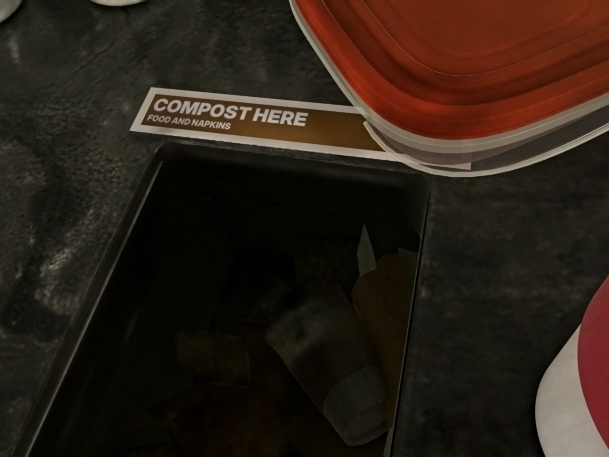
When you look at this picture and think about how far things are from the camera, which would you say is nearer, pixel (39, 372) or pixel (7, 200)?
Pixel (39, 372).
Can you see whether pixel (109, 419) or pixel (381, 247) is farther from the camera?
Pixel (381, 247).
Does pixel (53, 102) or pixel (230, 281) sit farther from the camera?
Pixel (230, 281).
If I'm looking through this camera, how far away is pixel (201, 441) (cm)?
35.8 cm.
